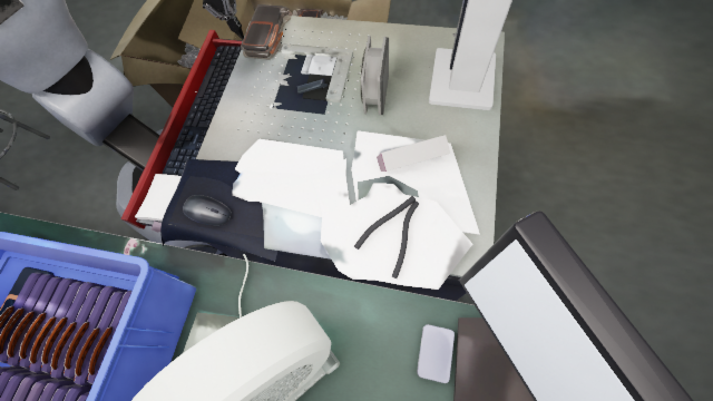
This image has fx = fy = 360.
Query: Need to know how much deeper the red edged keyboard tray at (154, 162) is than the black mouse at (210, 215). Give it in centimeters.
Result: 15.8 cm
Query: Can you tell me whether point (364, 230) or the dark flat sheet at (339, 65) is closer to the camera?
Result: point (364, 230)
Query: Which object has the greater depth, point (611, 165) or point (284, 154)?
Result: point (611, 165)
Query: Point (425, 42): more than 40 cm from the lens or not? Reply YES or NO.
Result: YES
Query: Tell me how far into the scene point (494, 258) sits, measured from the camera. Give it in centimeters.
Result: 39.4 cm
